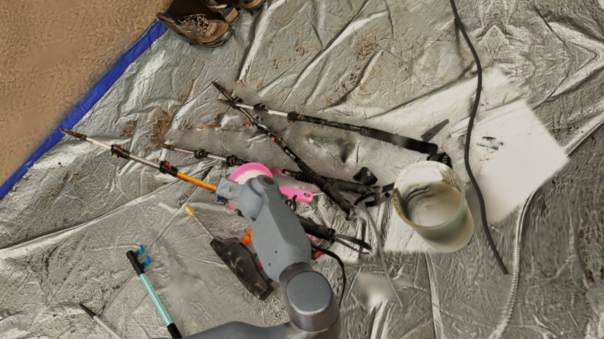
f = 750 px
distance from camera to the orange hiking pole at pixel (168, 169) in m? Just the number. -> 1.91
distance from camera to the black spray gun at pixel (254, 276) in m? Just the number. -> 2.09
distance from camera to the brown laced boot at pixel (217, 34) in m? Just the number. -> 2.46
distance from camera to the plastic container at pixel (435, 195) in m? Just the number. -> 1.99
